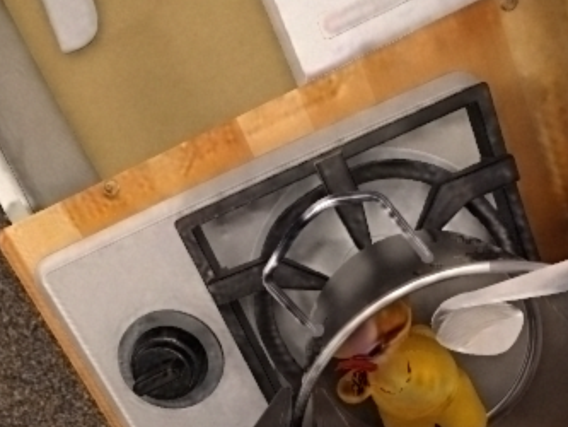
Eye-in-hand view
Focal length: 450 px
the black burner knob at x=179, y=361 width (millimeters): 33
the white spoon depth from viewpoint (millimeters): 158
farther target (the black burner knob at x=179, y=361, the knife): knife
